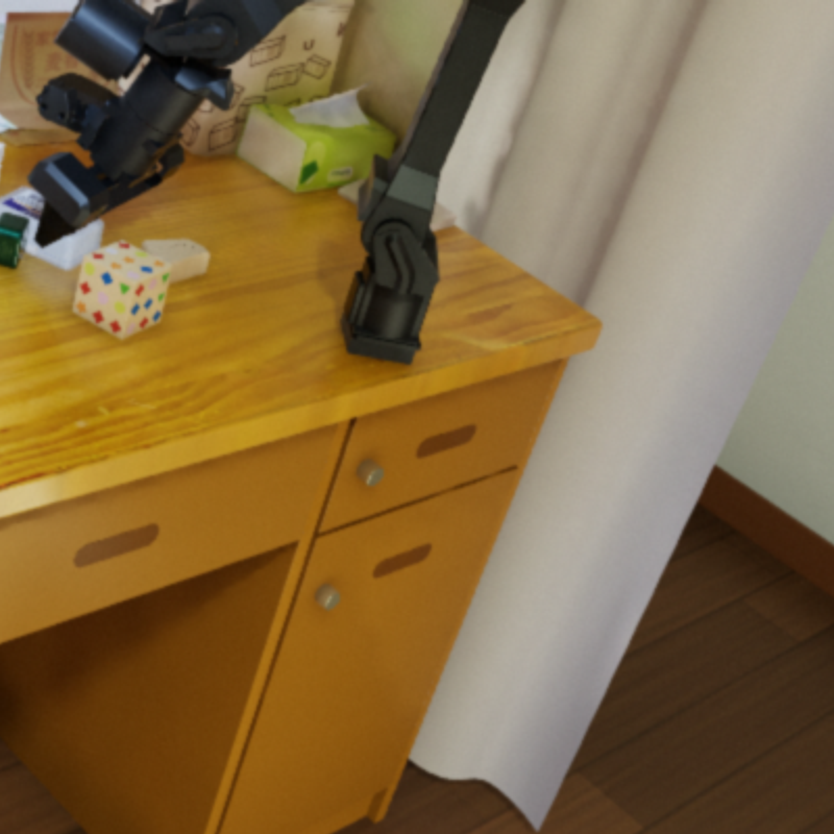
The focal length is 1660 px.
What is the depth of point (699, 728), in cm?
243.5
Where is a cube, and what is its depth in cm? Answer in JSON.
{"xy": [132, 276], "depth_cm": 139.7}
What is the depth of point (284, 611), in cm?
163.3
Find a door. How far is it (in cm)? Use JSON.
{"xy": [334, 649], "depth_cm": 174.2}
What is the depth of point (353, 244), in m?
1.701
